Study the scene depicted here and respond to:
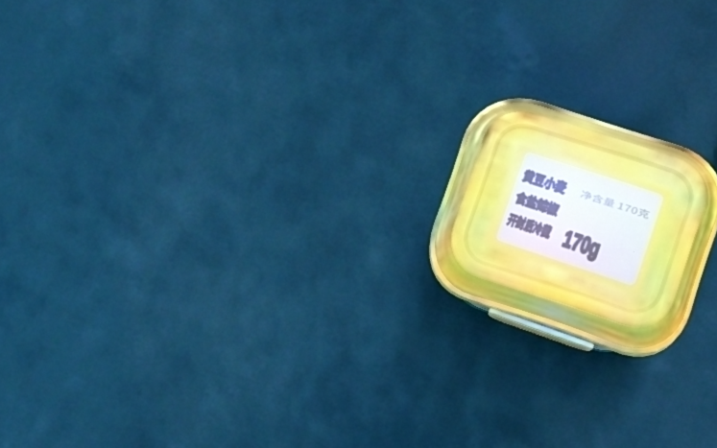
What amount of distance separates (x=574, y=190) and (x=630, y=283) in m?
0.036

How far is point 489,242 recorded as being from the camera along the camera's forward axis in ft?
1.185

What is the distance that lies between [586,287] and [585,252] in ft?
0.038

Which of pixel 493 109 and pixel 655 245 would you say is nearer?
pixel 655 245

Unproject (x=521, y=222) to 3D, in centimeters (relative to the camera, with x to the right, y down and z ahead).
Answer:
(5.5, -0.1, 36.1)

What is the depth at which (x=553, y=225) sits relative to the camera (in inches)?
14.17

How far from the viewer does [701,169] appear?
36.3cm

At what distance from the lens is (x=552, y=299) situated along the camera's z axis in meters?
0.355

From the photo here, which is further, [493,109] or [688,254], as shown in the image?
[493,109]

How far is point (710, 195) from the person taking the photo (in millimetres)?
360

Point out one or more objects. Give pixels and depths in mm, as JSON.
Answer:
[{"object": "tub", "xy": [554, 202], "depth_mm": 362}]

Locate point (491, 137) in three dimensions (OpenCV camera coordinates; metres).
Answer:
(0.046, -0.029, 0.368)

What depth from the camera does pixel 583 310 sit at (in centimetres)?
35.4

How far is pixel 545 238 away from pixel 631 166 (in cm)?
3.8

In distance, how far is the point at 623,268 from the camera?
0.354 m

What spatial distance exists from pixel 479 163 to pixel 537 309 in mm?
53

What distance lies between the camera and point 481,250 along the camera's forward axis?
0.361 metres
